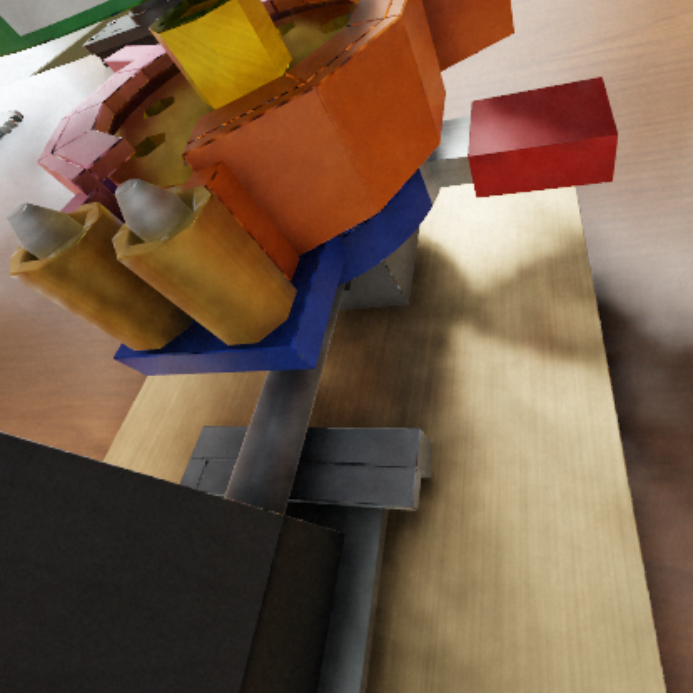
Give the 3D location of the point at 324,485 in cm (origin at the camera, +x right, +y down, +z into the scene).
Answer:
(-0.2, 2.6, 9.4)

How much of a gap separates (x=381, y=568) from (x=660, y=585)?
0.054 meters

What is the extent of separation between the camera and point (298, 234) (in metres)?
0.073

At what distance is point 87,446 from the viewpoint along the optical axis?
0.168 meters

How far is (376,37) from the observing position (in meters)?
0.057

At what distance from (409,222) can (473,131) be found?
0.025 metres

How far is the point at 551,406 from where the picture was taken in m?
0.088

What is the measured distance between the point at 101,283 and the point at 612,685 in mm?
100

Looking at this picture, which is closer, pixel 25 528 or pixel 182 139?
pixel 25 528

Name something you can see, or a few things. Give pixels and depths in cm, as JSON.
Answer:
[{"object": "red block", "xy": [505, 129], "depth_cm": 7.6}]

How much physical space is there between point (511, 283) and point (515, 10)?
21.1cm

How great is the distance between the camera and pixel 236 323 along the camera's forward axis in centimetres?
6.6

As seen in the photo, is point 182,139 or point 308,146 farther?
point 182,139

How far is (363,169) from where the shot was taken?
67 mm

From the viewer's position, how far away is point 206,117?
0.210ft

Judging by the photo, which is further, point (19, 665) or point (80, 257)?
point (80, 257)

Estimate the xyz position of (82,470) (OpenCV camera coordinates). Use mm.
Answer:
(-23, 10, 47)

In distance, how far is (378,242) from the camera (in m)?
0.085
